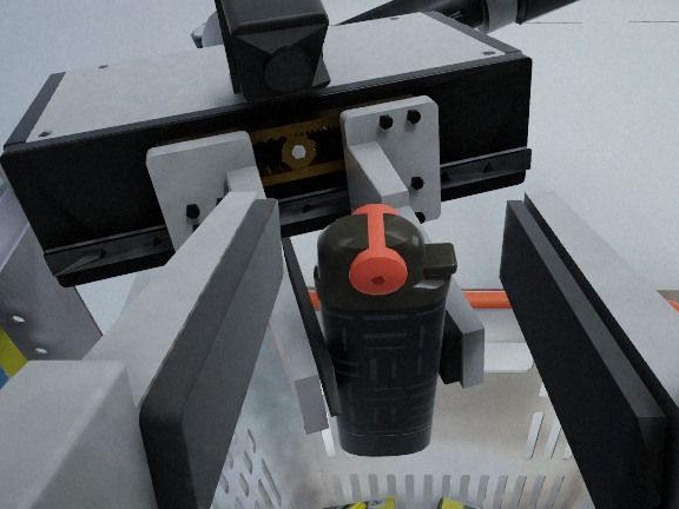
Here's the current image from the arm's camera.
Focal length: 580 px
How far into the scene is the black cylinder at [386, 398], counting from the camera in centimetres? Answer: 10.7 centimetres.
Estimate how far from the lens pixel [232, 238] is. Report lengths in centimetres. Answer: 6.8 centimetres.
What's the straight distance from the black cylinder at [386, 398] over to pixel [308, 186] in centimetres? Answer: 8.8 centimetres.
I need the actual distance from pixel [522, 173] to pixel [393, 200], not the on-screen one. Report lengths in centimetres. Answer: 8.0 centimetres.
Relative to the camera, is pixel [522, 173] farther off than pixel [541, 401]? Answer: No.
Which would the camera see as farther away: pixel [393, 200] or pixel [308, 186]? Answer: Pixel [308, 186].
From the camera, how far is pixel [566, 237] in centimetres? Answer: 6.5 centimetres.
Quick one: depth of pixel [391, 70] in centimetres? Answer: 17.7 centimetres.
